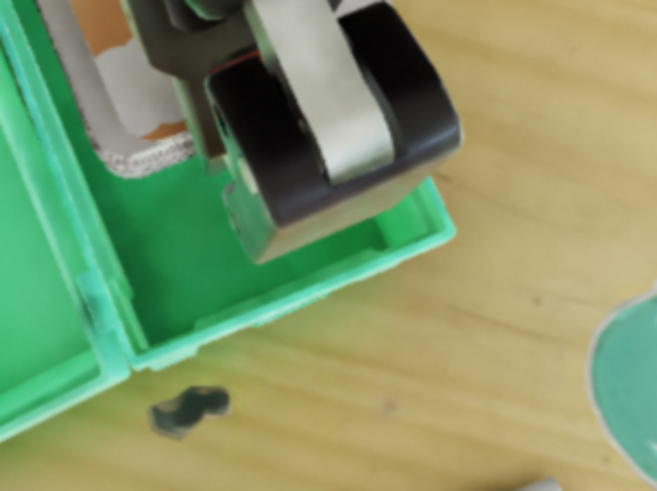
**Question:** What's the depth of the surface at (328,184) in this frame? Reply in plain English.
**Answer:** It's 16.9 cm away.

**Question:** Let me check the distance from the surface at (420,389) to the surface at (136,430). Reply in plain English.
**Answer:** I get 7.5 cm.

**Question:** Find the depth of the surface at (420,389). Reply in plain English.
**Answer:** It's 35.1 cm away.

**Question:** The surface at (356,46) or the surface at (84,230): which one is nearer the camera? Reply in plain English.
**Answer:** The surface at (356,46), it seems.

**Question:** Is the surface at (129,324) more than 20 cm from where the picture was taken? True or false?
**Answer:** true

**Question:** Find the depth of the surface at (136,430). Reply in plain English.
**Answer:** The surface at (136,430) sits about 34.2 cm away.

